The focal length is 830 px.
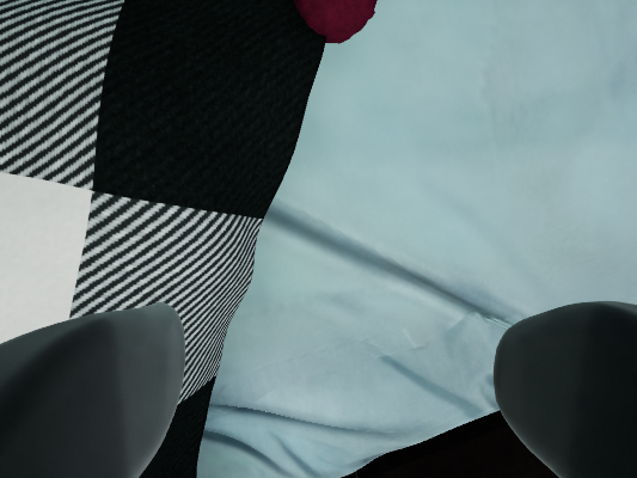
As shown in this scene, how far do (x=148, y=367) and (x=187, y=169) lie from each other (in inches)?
5.52

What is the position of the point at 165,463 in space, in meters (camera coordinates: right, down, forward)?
(-0.057, 0.083, 0.306)

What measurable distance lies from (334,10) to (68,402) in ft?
0.673

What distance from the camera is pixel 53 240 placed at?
24.0cm

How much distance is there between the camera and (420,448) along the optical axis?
0.549 meters

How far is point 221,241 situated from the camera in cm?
26.8

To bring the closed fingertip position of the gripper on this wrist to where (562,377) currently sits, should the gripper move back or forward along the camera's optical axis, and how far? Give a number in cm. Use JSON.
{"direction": "back", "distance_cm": 3.0}

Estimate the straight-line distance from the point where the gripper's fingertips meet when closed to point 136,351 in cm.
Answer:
4.0

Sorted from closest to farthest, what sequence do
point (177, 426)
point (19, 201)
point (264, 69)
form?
point (19, 201) < point (264, 69) < point (177, 426)

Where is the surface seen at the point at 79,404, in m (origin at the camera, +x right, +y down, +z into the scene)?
(-0.029, 0.020, 0.099)

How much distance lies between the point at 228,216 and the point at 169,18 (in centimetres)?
6.8

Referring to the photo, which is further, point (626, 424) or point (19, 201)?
point (19, 201)

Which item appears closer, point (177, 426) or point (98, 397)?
point (98, 397)

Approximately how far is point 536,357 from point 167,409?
0.057 metres

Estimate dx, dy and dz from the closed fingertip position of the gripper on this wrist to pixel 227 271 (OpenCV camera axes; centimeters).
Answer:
(-3.4, -0.6, 13.4)

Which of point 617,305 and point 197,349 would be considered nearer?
point 617,305

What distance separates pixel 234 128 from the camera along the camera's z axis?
0.874 ft

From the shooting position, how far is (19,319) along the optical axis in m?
0.240

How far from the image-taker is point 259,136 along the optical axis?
27.4cm

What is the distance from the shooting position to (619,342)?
9.8cm

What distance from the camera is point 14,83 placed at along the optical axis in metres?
0.242

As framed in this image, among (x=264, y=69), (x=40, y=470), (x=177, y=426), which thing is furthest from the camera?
(x=177, y=426)

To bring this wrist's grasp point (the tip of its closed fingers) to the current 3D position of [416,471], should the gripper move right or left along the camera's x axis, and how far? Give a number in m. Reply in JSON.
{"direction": "right", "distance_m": 0.060}

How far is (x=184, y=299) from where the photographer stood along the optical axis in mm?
267

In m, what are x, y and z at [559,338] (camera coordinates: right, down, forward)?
(0.033, 0.014, 0.116)
